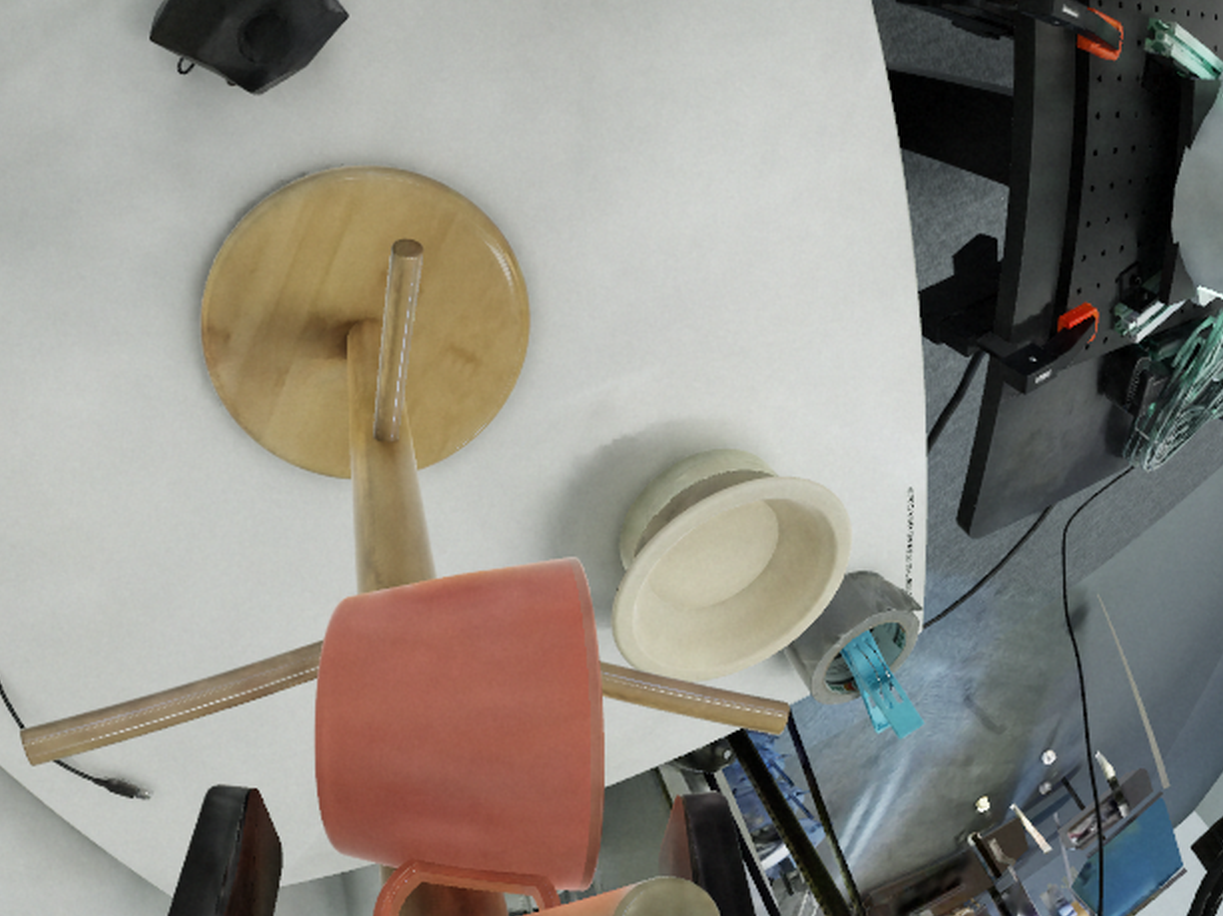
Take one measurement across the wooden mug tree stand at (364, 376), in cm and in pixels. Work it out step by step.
Physical size ≈ 15.9 cm
Edges: (265, 448), (520, 266)
Size in pixels = sqrt((520 - 265)^2 + (448 - 266)^2) = 313 px
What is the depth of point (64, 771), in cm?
48.1
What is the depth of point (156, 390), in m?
0.369
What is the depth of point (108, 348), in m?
0.354
